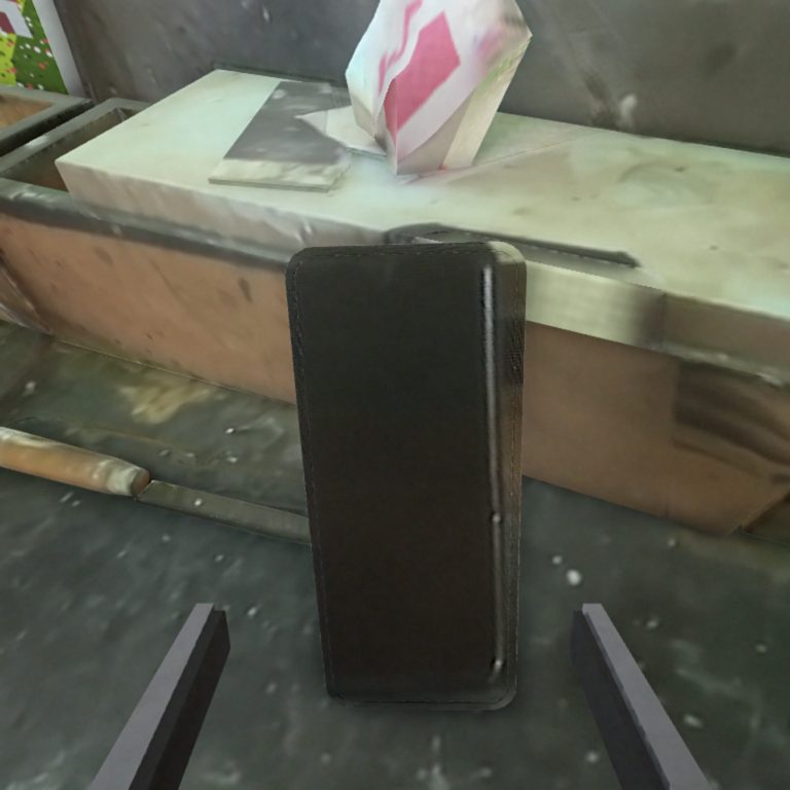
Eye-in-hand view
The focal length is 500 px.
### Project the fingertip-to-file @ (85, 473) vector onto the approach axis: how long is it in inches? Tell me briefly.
Roughly 4.6 inches ahead of the tips.

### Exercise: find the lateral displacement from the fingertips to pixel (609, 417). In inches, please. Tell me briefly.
Roughly 3.5 inches right.

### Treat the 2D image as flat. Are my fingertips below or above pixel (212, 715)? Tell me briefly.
The fingertips appear above pixel (212, 715) in the 2D image.

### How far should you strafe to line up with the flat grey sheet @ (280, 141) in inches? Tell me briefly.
2.0 inches left, approximately.

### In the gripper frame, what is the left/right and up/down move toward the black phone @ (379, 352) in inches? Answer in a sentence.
Translate 0.2 inches left and 1.9 inches up.

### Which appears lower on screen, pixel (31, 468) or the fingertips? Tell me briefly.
The fingertips are lower in the photo.

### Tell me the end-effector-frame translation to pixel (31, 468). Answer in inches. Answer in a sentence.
The hand-frame displacement from the fingertips to pixel (31, 468) is 7.0 inches left, 0.9 inches down and 4.8 inches forward.

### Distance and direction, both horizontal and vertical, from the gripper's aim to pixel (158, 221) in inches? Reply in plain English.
4.0 inches left and 3.5 inches up to line up with pixel (158, 221).

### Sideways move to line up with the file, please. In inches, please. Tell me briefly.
Close to 5.8 inches left.

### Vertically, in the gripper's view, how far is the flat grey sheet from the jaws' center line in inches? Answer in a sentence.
Moving 4.8 inches up aligns it.

